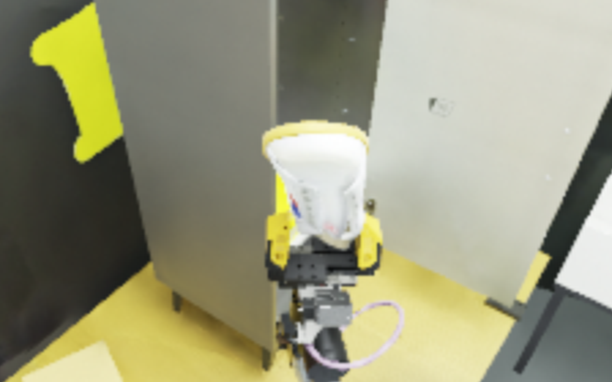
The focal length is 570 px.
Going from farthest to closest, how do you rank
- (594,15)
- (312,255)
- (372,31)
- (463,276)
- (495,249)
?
(463,276) → (495,249) → (372,31) → (594,15) → (312,255)

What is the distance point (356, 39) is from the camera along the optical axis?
1.070 metres

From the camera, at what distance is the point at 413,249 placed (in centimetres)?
126.0

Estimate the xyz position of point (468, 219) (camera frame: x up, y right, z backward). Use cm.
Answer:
(-5.6, 31.3, -113.2)

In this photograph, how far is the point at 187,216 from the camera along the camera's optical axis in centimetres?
101.2

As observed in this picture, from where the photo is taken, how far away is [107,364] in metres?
1.167

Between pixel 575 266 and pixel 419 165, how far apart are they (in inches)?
32.25

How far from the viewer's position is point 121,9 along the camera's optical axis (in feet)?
2.602

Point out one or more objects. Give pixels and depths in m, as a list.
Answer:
- grey cabinet (520, 69): 0.909 m
- white canvas shoe (307, 175): 0.527 m

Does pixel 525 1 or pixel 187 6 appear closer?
pixel 187 6

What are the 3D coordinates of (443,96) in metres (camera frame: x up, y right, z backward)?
(0.163, 0.237, -1.008)

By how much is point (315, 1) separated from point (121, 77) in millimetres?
399

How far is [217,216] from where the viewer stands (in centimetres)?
95.5

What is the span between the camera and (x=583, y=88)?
0.875 m

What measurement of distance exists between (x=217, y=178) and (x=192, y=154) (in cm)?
5.5

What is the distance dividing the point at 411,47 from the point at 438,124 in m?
0.148

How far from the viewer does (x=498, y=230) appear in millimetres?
1107

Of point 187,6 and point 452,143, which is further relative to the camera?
point 452,143
